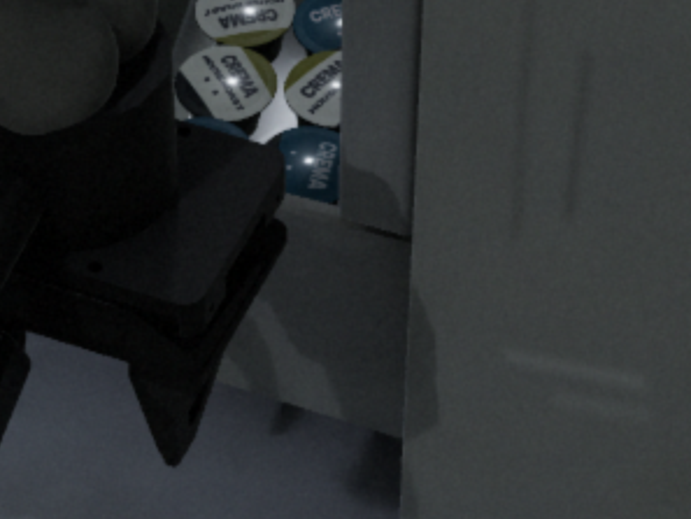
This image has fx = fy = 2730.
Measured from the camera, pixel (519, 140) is 76.9 cm away.
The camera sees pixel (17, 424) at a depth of 99.7 cm.
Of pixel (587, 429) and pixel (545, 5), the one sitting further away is pixel (587, 429).
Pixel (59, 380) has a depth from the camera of 101.0 cm.
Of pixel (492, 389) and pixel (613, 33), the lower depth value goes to pixel (613, 33).
